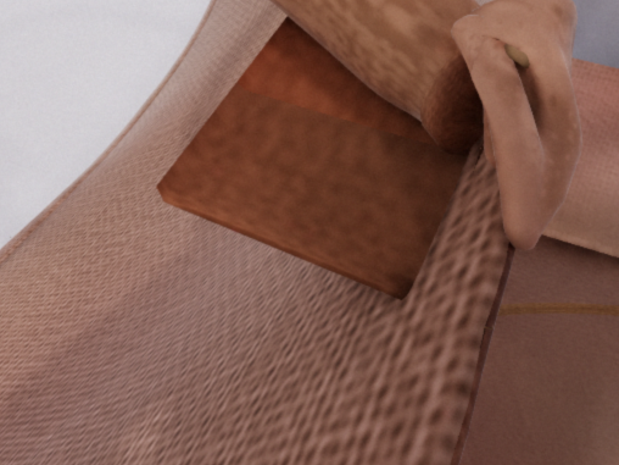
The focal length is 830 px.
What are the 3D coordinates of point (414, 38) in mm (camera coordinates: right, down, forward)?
(10, -19, 81)

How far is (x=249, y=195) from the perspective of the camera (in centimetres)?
8.4

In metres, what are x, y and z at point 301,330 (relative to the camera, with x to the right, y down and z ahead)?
(-0.001, 0.011, 0.097)

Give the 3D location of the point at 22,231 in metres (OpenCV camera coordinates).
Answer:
(-0.108, 0.000, 0.304)

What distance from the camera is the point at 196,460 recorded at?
9.4 centimetres

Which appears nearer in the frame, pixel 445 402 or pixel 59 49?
pixel 445 402

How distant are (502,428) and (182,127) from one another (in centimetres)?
14.5

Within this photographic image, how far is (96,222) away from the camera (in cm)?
26.8

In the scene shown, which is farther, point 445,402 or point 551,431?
point 551,431

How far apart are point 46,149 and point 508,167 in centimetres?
34.7

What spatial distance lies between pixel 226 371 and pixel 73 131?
12.10 inches

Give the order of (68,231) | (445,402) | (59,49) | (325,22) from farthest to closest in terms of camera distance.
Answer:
(59,49) > (68,231) > (325,22) > (445,402)

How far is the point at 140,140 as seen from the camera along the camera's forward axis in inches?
12.10

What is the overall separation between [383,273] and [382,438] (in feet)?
0.061

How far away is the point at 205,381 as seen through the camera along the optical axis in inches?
4.53

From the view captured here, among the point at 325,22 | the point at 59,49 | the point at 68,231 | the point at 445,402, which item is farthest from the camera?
the point at 59,49

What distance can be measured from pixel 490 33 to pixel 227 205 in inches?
1.17

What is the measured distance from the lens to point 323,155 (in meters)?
0.088

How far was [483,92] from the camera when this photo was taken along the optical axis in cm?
7.3

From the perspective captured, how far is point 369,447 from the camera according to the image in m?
0.066

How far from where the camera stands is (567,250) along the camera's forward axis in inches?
12.80

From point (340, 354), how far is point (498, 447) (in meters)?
0.209
